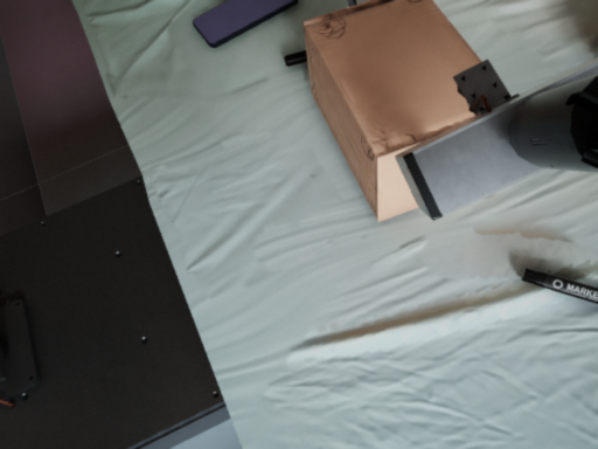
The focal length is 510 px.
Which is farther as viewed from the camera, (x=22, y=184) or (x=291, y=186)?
(x=22, y=184)

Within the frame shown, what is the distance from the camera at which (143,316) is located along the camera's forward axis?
36.16 inches

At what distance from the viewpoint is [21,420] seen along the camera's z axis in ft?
2.799

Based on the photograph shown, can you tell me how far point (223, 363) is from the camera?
0.499 m

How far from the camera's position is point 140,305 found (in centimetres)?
92.9

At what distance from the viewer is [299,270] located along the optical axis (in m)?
0.537

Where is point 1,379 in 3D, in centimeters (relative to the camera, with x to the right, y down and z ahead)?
(-49.0, 25.5, 83.8)

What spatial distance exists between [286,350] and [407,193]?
0.199 m

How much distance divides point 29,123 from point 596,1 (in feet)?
5.403

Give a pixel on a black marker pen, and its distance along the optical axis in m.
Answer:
(574, 288), 0.482 m

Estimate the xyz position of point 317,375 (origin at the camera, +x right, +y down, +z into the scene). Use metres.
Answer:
(0.017, 0.144, 0.484)

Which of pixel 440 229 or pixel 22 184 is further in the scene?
pixel 22 184

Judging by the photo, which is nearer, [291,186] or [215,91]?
[291,186]

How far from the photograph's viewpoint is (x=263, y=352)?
49.8 cm

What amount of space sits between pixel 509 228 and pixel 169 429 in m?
0.622

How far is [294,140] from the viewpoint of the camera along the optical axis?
0.618 meters

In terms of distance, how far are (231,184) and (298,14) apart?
0.291m

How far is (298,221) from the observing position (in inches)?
22.24
